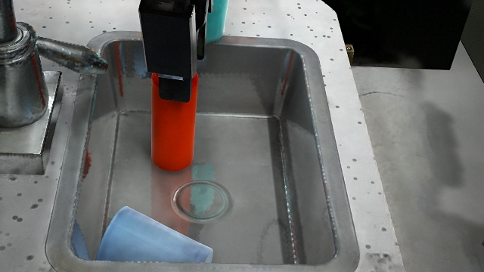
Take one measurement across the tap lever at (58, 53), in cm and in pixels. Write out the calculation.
Real size ≈ 1.6 cm
Endpoints: (55, 63), (63, 41)
Size in the image = √((63 − 55)² + (63 − 41)²) = 23 px
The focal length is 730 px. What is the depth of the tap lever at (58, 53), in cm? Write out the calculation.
Distance = focal length × real size / size in the image = 730 × 1.6 / 23 = 50.8 cm
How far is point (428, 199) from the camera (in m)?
1.284
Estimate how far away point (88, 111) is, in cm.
52.0
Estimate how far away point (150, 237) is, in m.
0.469
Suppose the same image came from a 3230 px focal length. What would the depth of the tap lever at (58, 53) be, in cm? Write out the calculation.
Distance = focal length × real size / size in the image = 3230 × 1.6 / 23 = 224.7 cm
